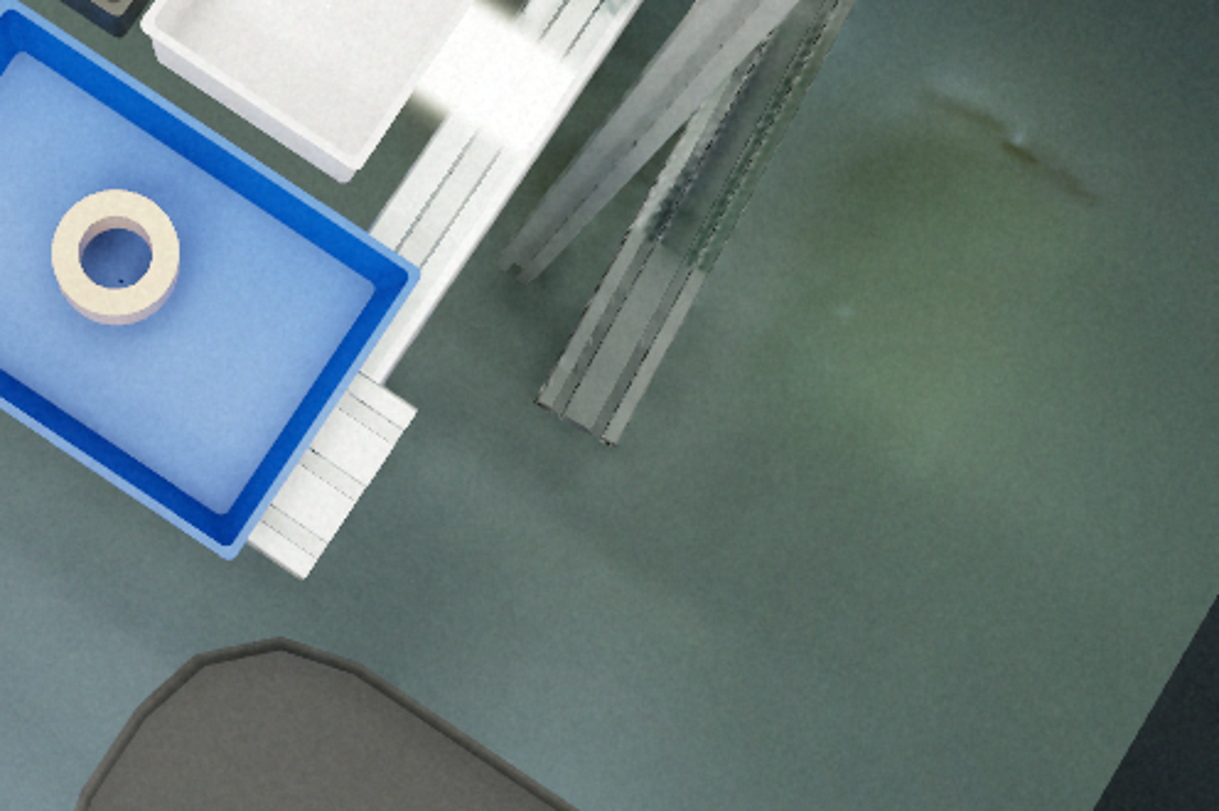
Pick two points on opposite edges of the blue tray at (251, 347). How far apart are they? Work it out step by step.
True size ≈ 15.1 cm
Opposite edges: (18, 420), (212, 130)
Size in pixels = √((212 - 18)² + (420 - 130)²) = 349 px
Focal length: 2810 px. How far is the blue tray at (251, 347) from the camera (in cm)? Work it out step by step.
Depth = focal length × true size / size in pixels = 2810 × 15.1 / 349 = 121.6 cm
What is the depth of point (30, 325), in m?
1.237
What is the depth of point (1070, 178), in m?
2.072
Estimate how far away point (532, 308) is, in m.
2.020
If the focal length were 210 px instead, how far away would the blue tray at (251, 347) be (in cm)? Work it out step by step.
Depth = focal length × true size / size in pixels = 210 × 15.1 / 349 = 9.1 cm
